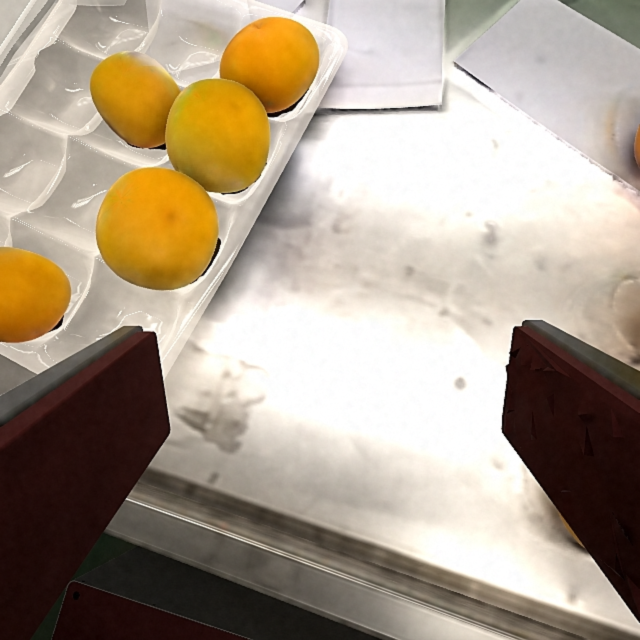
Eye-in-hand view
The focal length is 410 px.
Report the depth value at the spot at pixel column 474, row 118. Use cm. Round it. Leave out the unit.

21

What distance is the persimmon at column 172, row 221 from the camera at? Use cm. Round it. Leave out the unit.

16

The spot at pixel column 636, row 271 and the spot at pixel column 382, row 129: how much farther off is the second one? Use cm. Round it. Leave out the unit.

3

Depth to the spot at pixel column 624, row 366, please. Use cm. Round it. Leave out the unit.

5

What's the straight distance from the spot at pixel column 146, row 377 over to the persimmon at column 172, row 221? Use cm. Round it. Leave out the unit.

11

